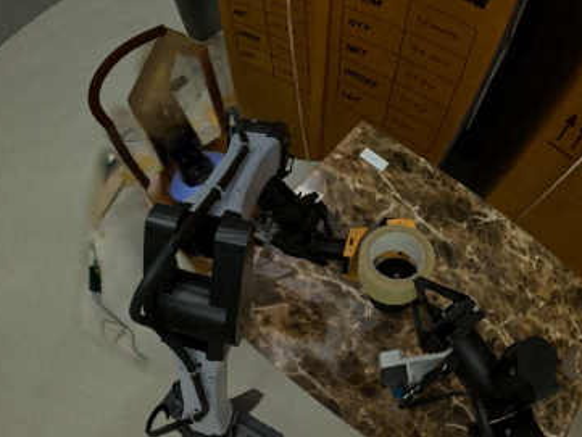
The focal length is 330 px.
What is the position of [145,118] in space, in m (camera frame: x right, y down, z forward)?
(-0.569, -0.387, 1.146)

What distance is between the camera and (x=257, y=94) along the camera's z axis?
142.9cm

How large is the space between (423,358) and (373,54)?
872 mm

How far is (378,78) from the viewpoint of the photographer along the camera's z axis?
95.4cm

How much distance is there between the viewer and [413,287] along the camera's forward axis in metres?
0.406

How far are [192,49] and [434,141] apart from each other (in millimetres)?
885

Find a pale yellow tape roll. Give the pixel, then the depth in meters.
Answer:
(382,241), 0.473 meters

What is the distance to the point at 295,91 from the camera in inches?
47.68

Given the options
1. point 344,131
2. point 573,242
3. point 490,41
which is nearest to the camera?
point 490,41

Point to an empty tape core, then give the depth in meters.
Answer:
(571, 358), 0.503 meters

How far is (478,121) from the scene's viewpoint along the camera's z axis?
1.459 metres

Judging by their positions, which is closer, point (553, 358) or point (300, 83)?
point (553, 358)

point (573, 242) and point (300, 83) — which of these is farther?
point (300, 83)

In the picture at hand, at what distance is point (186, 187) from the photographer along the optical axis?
1.089m

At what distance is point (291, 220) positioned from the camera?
0.504 m

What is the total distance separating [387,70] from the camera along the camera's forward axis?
2.961ft

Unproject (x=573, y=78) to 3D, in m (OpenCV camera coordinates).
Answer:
(0.703, -0.320, 0.534)

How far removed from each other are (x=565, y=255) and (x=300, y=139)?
1.209 meters

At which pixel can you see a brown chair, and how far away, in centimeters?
(158,105), 112.1 centimeters

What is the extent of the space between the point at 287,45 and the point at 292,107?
300 millimetres
